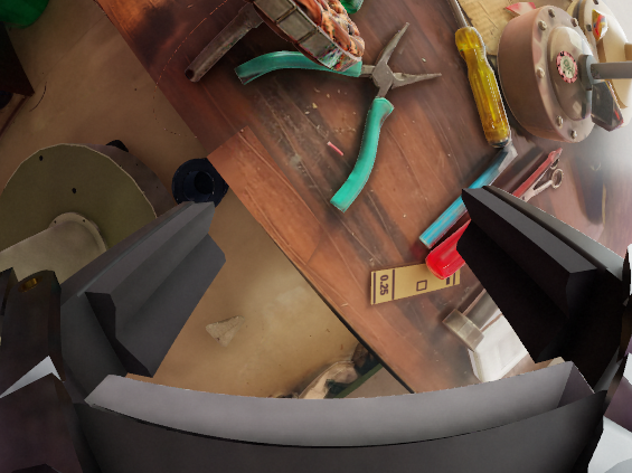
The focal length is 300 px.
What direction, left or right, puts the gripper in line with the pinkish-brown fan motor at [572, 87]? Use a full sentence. With respect to the fingers, the pinkish-brown fan motor at [572, 87] is located on the right.
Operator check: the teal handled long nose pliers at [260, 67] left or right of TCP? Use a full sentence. The teal handled long nose pliers at [260, 67] is positioned to the gripper's left.
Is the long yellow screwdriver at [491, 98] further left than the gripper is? No
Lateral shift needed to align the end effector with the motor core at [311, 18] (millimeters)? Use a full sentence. The left/right gap between the gripper fingers and the motor core at [311, 18] measures 12 millimeters to the left.
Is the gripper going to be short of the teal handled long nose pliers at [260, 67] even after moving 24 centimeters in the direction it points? No
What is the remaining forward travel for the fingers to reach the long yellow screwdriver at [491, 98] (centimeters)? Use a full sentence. The fingertips would come level with the long yellow screwdriver at [491, 98] after a forward move of 15.3 centimeters.
